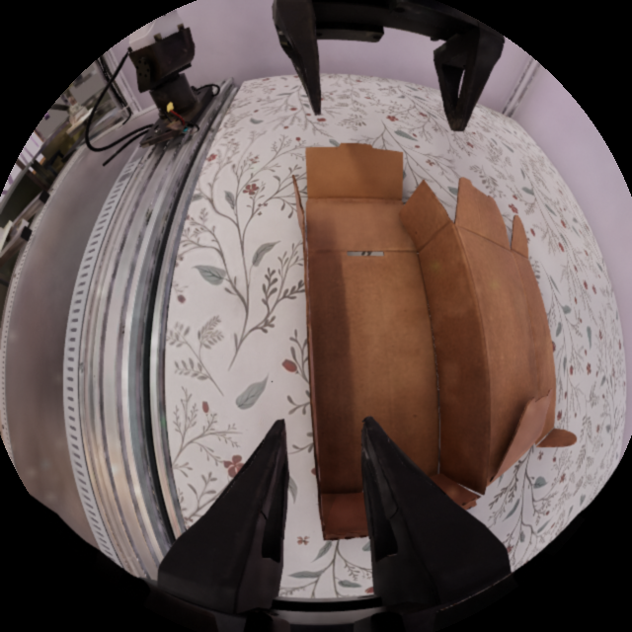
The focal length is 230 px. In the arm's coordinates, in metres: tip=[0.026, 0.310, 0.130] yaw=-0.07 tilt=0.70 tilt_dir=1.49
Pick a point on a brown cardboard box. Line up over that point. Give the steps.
Brown cardboard box: pixel (459, 260)
Spot straight below the gripper: (322, 411)
Error right in the image ≈ 0.088 m
Error up in the image ≈ 0.088 m
Image right, in the arm's axes = (cos(yaw), sin(yaw)) = (cos(-0.07), sin(-0.07)) = (0.998, -0.070)
Image up, in the arm's axes = (-sin(yaw), cos(yaw)) = (0.070, 0.998)
Move = error right × image right + error up × image up = 0.088 × (0.998, -0.070) + 0.088 × (0.070, 0.998) = (0.094, 0.082) m
New position = tip + move = (0.026, 0.310) + (0.094, 0.082) = (0.120, 0.392) m
Distance to move = √(0.094² + 0.082²) = 0.125 m
Lined up before moving (within 0.02 m)? 0.125 ≥ 0.02, so no
